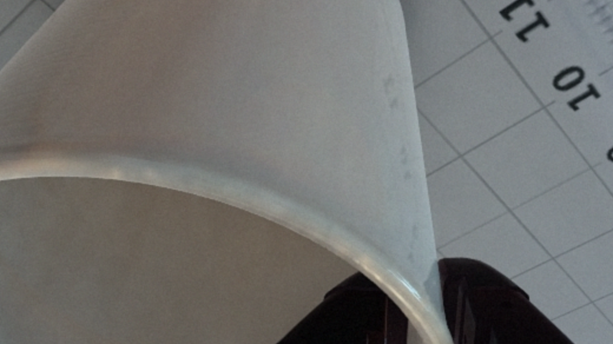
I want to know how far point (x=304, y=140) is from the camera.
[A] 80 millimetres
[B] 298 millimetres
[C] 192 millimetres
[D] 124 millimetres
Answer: [A] 80 millimetres
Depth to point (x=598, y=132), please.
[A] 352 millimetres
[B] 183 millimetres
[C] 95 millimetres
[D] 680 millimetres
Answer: [B] 183 millimetres
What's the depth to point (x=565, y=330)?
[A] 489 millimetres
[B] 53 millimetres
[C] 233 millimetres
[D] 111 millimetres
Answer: [C] 233 millimetres
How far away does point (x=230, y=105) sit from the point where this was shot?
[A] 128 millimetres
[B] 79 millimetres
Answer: [B] 79 millimetres
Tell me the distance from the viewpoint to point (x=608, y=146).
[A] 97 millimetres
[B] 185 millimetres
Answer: [B] 185 millimetres
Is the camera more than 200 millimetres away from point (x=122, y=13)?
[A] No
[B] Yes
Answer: [A] No
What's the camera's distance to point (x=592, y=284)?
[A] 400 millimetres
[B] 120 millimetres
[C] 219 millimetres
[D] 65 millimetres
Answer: [C] 219 millimetres
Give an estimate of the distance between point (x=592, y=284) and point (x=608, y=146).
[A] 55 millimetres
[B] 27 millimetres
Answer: [A] 55 millimetres
